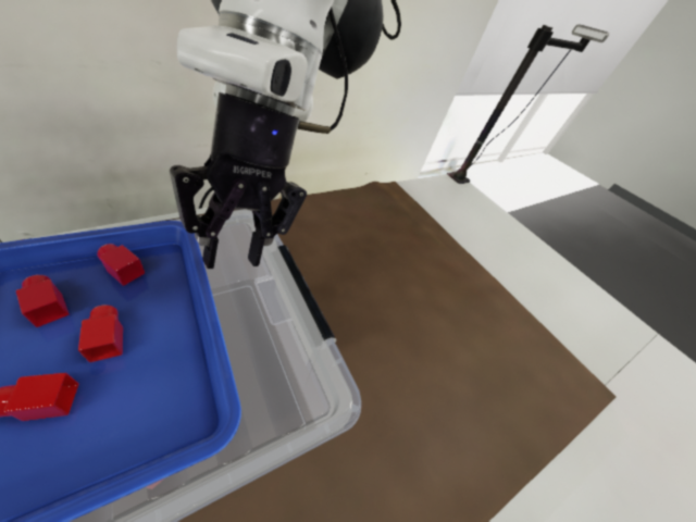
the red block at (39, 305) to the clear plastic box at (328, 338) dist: 336 millimetres.
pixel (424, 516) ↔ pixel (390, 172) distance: 1794 millimetres.
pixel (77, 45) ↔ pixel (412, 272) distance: 1151 millimetres.
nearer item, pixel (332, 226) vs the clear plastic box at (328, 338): The clear plastic box at (328, 338).
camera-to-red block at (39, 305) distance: 300 millimetres.
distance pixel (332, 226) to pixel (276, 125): 570 millimetres.
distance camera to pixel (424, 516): 436 millimetres.
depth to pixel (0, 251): 334 millimetres.
